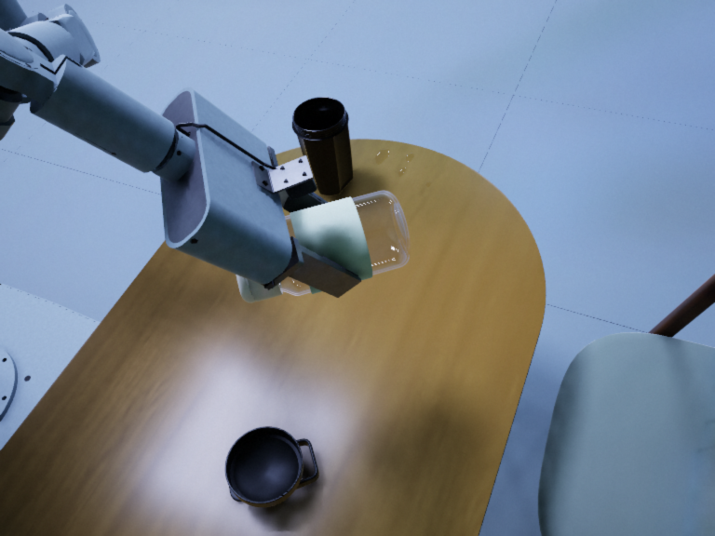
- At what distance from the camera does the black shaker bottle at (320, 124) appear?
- Maybe 93.1 cm.
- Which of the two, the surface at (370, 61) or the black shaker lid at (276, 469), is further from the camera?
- I think the surface at (370, 61).
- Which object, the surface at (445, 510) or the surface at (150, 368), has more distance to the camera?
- The surface at (150, 368) sits farther back.
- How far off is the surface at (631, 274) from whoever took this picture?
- It's about 151.5 cm away.
